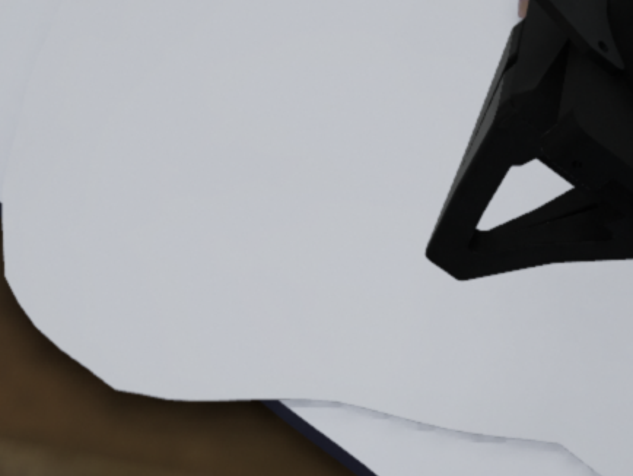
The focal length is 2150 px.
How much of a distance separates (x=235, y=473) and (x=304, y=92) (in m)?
0.18

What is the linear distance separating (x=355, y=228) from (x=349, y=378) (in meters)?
0.07

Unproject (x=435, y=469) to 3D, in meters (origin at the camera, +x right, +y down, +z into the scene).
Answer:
(0.042, 0.082, 0.764)

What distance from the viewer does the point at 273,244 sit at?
831 millimetres

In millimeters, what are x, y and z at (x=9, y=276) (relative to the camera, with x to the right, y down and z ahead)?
(-116, 15, 826)

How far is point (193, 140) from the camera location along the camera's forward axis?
867mm

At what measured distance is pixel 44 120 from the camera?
2.878 feet

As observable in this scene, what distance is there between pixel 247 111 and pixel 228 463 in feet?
0.53

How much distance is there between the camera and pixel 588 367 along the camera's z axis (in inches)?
30.95

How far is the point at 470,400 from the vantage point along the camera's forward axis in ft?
2.56

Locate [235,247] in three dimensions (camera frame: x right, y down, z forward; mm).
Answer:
(-31, 4, 830)

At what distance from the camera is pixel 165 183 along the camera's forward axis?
85.3cm

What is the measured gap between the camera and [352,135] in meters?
0.86

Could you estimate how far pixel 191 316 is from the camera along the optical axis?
2.657 ft

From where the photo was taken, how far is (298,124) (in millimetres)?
870
